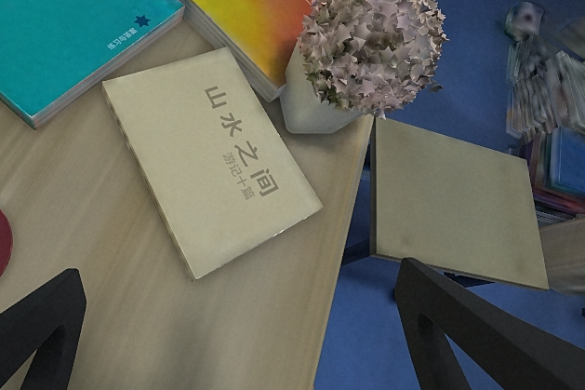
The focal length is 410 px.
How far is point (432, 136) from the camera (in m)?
0.90
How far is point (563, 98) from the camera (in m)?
1.50
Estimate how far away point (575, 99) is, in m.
1.46
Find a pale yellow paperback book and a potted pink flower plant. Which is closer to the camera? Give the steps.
Pale yellow paperback book: pixel (223, 162), depth ≈ 37.6 cm
Potted pink flower plant: pixel (350, 66), depth ≈ 31.5 cm
Compare the depths: 31.5 < 37.6
Closer: potted pink flower plant
